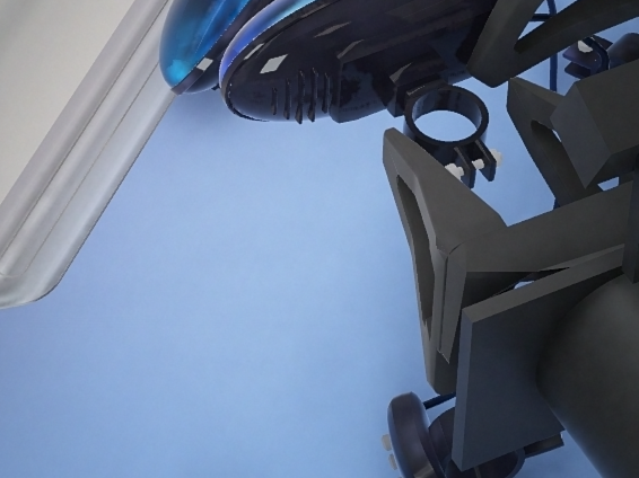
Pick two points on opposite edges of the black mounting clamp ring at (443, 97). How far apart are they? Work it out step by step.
Physical size: about 3.8 cm
Opposite edges: (410, 90), (501, 164)
Size in pixels = sqrt((501 - 410)^2 + (164 - 90)^2) = 117 px
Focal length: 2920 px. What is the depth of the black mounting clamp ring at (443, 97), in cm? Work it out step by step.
Depth = focal length * physical size / size in pixels = 2920 * 3.8 / 117 = 94.8 cm
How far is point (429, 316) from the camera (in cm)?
87.2
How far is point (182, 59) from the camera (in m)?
1.05
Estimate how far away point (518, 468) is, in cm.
93.6
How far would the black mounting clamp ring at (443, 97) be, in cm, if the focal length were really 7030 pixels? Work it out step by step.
Depth = focal length * physical size / size in pixels = 7030 * 3.8 / 117 = 228.3 cm
